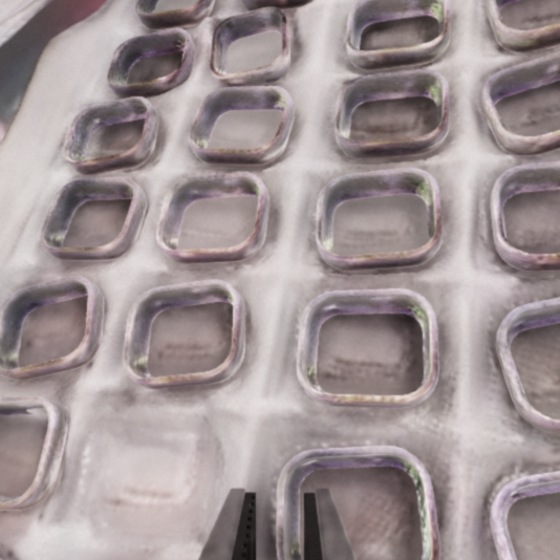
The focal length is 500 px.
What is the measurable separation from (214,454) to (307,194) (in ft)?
0.379

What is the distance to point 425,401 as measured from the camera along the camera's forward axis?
6.78 inches

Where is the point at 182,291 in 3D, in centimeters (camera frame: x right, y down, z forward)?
(-4.0, 0.5, 21.0)

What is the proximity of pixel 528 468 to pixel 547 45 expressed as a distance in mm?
180

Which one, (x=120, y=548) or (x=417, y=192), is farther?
(x=417, y=192)

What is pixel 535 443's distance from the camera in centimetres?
15.2

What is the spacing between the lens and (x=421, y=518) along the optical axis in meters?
0.155

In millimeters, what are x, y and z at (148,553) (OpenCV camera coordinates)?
(-45, 94, 172)

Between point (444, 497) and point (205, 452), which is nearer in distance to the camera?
point (444, 497)

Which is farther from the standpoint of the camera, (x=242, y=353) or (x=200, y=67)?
(x=200, y=67)

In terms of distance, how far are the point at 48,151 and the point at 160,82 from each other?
0.071 meters

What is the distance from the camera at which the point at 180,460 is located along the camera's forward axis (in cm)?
18.8

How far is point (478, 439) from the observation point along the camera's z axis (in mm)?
154

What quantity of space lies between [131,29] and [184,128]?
105mm

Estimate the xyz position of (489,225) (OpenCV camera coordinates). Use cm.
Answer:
(8.2, -2.1, 19.6)

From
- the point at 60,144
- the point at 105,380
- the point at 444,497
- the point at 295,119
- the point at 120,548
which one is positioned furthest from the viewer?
the point at 60,144

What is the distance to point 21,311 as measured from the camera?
0.776ft

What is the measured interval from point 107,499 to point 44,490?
0.94 inches

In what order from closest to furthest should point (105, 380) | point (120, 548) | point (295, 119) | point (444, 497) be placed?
point (444, 497) < point (120, 548) < point (105, 380) < point (295, 119)

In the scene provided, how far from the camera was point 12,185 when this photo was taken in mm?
272

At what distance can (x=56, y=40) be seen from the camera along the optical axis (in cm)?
33.7

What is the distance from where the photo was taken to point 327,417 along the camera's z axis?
17.5 cm

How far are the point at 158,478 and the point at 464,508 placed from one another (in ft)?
0.352
